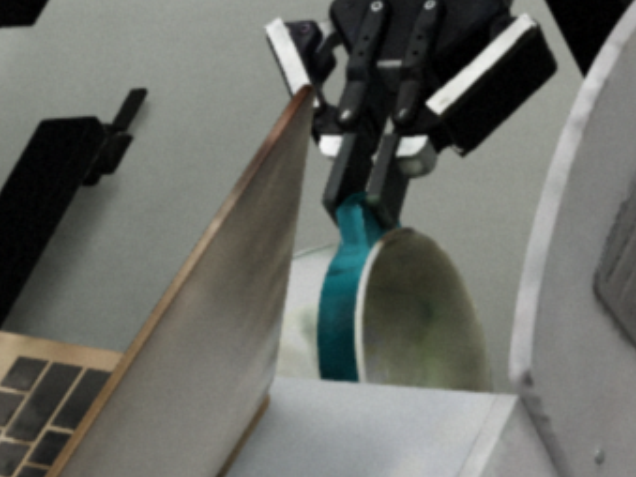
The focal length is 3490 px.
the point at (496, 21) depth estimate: 152 cm
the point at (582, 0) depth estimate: 219 cm
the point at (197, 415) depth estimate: 128 cm
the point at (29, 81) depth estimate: 312 cm
